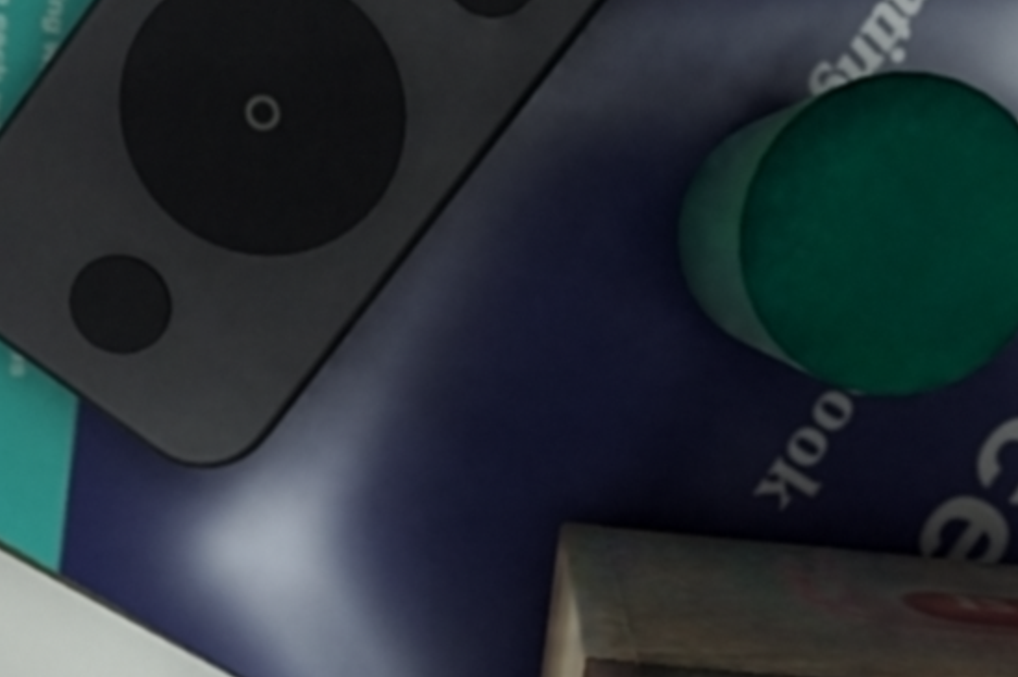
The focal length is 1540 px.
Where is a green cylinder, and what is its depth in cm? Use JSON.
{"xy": [944, 185], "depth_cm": 14.4}
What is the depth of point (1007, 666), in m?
0.163
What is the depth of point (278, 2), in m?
0.180
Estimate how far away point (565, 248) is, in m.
0.198
